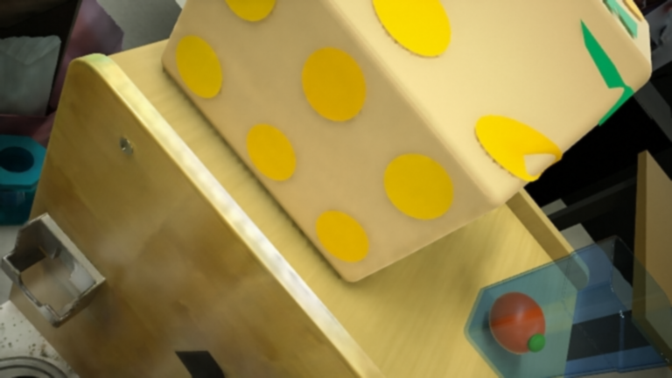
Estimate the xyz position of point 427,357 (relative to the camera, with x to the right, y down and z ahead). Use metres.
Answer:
(0.059, 0.108, 0.283)

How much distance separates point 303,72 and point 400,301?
16.5cm

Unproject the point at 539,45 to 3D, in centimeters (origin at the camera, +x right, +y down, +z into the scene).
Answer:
(8.7, -6.2, 18.9)

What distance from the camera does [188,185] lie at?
0.732ft

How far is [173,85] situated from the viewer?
0.263 m

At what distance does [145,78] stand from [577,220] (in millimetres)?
1351

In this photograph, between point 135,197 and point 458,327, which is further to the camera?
point 458,327

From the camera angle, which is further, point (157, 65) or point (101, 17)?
point (101, 17)

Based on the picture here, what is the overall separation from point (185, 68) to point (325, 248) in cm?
12.9

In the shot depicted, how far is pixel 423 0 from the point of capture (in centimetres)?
18.6

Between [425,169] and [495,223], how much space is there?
24.0cm

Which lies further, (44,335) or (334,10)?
(44,335)

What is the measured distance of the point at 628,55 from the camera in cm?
19.1

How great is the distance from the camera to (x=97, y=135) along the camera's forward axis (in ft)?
0.804

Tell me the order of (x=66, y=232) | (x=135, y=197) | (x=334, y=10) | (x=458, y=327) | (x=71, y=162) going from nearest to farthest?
1. (x=334, y=10)
2. (x=135, y=197)
3. (x=71, y=162)
4. (x=458, y=327)
5. (x=66, y=232)

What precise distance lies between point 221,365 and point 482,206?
21.7 centimetres

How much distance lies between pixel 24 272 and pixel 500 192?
47.1 cm

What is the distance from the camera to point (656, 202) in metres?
1.032

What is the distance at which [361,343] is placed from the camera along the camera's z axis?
0.257 m

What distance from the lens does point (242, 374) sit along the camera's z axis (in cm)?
29.7

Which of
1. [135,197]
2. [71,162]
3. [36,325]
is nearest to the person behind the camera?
[135,197]

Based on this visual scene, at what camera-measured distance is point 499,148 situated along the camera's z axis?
0.187 metres

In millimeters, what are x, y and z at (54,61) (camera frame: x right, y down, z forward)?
(-595, -269, 930)
